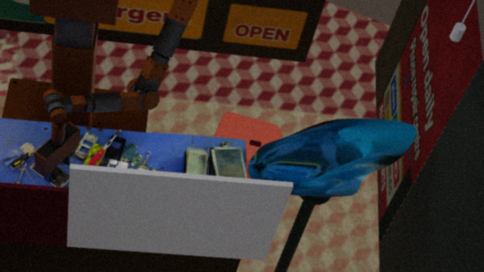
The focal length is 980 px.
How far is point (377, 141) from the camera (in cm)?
333.8
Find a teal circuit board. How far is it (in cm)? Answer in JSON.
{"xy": [127, 153], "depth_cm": 321.9}
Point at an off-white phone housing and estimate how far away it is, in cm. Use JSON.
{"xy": [82, 152], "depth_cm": 318.8}
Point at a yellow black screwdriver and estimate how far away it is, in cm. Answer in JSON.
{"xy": [20, 159], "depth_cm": 311.2}
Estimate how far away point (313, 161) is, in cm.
335.8
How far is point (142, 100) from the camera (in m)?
3.011
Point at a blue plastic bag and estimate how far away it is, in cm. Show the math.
Pixel: (314, 153)
Endpoints: (252, 157), (400, 157)
Size in the image = 400 - 252 = 148 px
True size ≈ 51.1 cm
Depth = focal length * true size / size in the image = 980 * 51.1 / 148 = 338.4 cm
